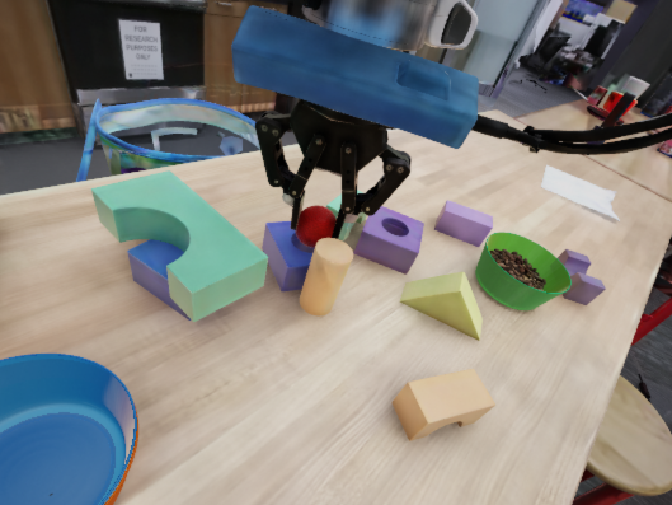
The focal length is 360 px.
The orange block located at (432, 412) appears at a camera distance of 29.2 cm.
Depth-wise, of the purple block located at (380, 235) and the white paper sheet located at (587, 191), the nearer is the purple block.
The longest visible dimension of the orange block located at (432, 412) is 8.3 cm.
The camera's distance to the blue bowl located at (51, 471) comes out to 22.4 cm.
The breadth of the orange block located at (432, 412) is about 4.0 cm.
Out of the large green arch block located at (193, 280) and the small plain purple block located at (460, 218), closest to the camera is the large green arch block.
